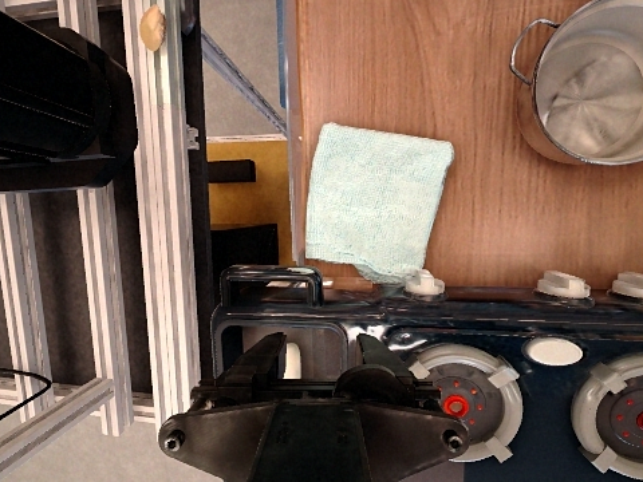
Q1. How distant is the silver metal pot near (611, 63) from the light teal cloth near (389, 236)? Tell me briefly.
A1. Somewhere around 19.2 cm.

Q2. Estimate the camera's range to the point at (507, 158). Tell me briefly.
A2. About 19.4 cm.

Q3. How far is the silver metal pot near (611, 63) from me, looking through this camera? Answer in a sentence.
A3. The silver metal pot near (611, 63) sits about 17.5 cm away.

